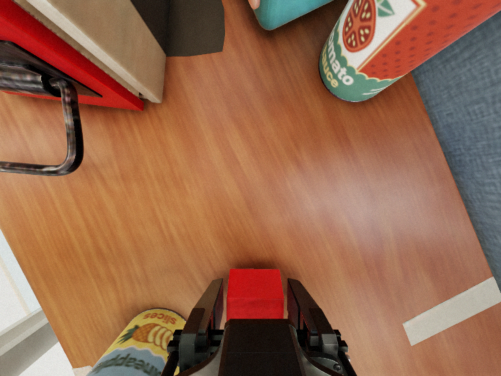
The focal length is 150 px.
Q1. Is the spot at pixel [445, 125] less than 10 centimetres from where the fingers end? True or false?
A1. false

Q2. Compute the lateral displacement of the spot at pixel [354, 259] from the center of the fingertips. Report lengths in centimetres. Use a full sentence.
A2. Seen from the wrist camera, the spot at pixel [354, 259] is offset from the fingertips by 9.5 centimetres right.

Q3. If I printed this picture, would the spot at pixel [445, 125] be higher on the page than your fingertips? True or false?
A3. True.

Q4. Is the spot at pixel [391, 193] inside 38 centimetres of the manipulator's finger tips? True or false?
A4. true

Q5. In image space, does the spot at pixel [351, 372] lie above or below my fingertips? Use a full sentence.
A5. The spot at pixel [351, 372] appears below the fingertips in the picture.

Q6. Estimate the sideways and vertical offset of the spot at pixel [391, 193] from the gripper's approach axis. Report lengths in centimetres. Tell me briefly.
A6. Go 12.8 centimetres right and 8.5 centimetres up.

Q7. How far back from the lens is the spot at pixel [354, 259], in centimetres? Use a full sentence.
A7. The spot at pixel [354, 259] has a depth from the camera of 14.6 centimetres.

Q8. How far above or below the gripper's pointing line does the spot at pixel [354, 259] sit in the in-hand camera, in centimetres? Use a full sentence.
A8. In the tool frame, the up-or-down offset from the tool line to the spot at pixel [354, 259] is 2.2 centimetres up.

